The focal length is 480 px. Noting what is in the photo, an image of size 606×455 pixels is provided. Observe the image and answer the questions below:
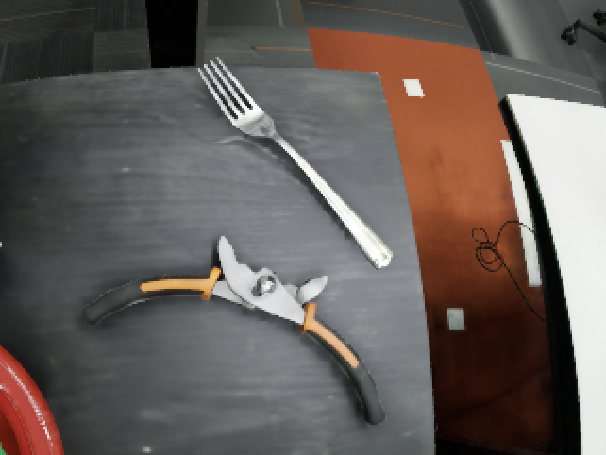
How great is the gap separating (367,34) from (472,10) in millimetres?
492

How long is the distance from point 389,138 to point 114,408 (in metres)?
0.28

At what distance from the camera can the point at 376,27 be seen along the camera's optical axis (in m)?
1.37

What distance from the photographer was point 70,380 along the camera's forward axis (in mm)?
258

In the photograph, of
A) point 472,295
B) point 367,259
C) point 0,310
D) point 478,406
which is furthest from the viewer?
point 472,295

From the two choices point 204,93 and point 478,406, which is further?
point 478,406

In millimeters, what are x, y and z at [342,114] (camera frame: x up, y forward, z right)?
(87, 363, 32)

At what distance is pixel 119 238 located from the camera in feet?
0.96

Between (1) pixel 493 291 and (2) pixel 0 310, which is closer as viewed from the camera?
(2) pixel 0 310

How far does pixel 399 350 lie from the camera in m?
0.32

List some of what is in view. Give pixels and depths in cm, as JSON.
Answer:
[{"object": "pliers", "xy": [250, 284], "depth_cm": 29.2}]

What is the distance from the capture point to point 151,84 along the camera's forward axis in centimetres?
33.4

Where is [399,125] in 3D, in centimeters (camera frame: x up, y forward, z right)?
(27.6, 127.1, 26.7)

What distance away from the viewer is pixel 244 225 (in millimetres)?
316

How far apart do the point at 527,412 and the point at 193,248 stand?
1165 mm

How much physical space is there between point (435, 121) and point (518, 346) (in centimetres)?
63.9

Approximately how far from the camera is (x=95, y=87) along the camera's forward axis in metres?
0.32

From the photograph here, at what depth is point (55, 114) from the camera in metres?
0.31
